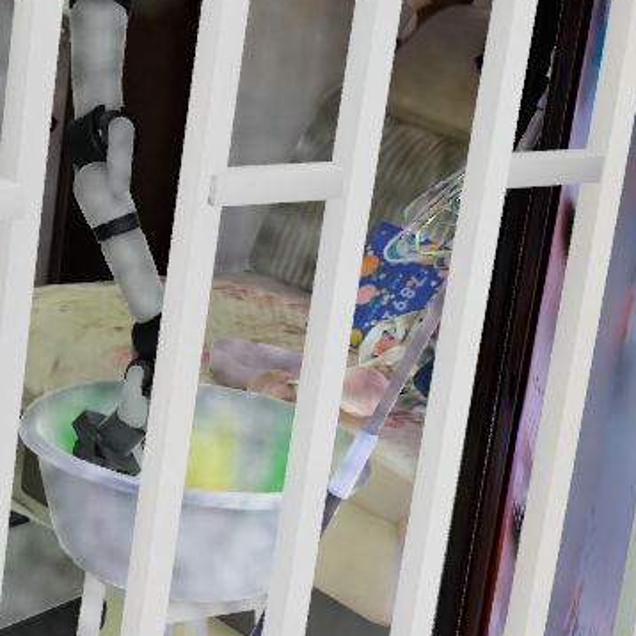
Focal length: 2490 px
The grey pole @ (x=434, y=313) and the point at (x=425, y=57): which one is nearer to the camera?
The grey pole @ (x=434, y=313)

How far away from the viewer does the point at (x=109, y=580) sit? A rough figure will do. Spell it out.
Three hundred thirty-one centimetres

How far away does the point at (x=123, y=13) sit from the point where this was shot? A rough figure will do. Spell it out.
Three hundred forty-eight centimetres

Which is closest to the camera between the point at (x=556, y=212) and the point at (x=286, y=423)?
The point at (x=556, y=212)

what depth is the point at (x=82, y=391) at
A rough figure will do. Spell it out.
Three hundred fifty-three centimetres

